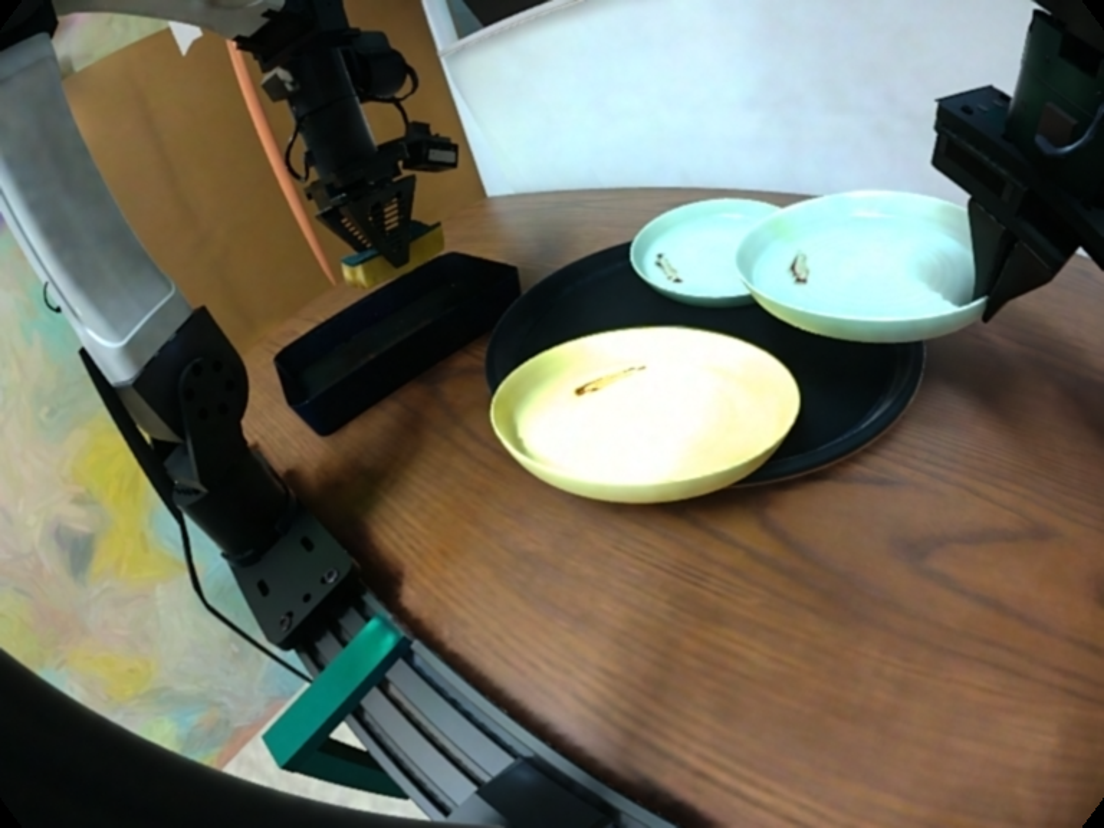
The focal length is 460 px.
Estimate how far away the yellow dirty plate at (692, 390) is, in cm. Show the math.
Real size: about 18.1 cm
Edge pixels: (491, 416), (796, 416)
Apparent size = 796 - 491 = 305 px
Distance = focal length * real size / apparent size = 460 * 18.1 / 305 = 27.3 cm
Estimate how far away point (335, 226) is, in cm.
36.1
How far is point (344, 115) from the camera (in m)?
0.29
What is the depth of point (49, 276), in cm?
12.2
